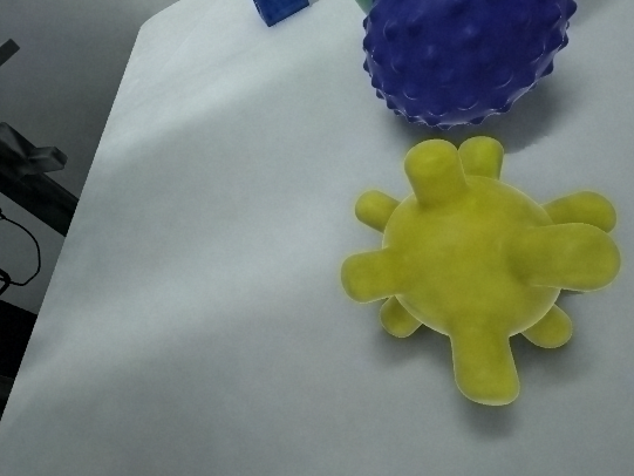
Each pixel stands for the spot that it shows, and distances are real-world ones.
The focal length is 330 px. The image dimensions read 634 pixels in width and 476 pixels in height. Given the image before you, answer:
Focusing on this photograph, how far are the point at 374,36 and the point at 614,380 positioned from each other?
0.474 ft

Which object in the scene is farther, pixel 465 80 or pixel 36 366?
pixel 36 366

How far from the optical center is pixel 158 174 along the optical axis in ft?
0.832

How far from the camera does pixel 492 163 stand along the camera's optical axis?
0.104 meters

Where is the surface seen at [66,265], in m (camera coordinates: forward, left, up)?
(0.226, 0.179, -0.018)

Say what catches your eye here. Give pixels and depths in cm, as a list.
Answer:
- yellow microbe toy (462,265): 8.3 cm

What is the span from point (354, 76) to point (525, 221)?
0.632 ft

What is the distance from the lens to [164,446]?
0.136 m

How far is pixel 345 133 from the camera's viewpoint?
0.667 ft

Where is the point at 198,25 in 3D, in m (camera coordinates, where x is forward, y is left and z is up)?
(0.468, 0.187, 0.335)

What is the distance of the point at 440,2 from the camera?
0.114m

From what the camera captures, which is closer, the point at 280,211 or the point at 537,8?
the point at 537,8

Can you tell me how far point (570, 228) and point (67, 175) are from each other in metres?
1.101

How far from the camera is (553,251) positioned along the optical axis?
0.068 meters

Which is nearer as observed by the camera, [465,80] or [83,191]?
[465,80]

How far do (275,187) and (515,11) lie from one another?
0.136m

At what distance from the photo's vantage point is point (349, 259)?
0.091m

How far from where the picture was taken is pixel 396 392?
0.120 meters
